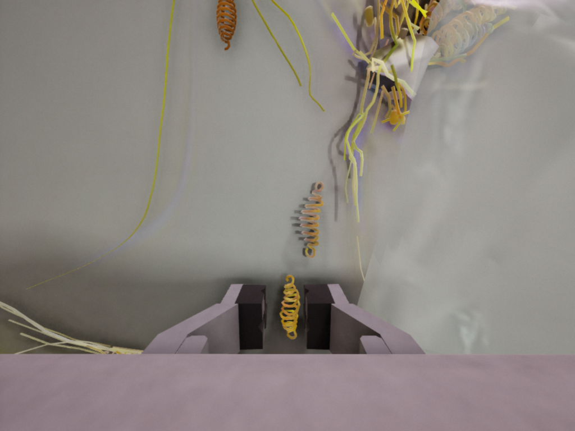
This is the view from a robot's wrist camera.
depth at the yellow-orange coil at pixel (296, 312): 9.3 cm.
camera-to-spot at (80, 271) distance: 9.7 cm.
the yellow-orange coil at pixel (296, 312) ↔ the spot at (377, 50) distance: 10.9 cm.
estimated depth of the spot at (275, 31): 8.3 cm.
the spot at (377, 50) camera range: 7.8 cm.
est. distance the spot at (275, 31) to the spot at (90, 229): 11.6 cm.
